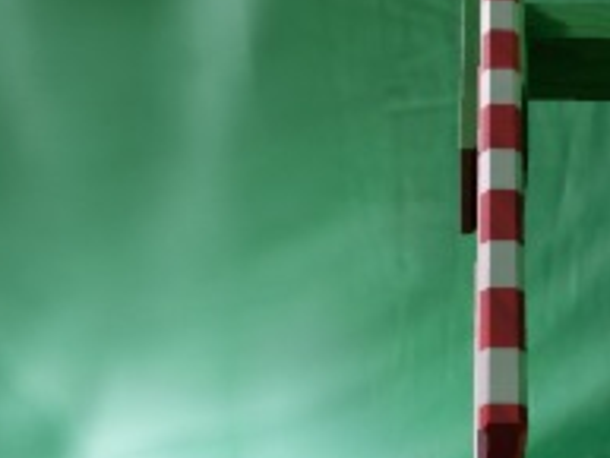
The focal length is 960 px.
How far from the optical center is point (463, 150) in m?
0.189

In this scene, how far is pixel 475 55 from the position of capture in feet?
0.671

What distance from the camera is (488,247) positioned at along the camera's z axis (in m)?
0.083

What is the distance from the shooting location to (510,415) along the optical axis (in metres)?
0.073

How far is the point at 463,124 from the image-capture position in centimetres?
19.3

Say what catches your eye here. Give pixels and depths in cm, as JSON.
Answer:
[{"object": "red rectangular board", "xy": [504, 326], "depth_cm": 7.8}]

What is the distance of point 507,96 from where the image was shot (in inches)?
3.70
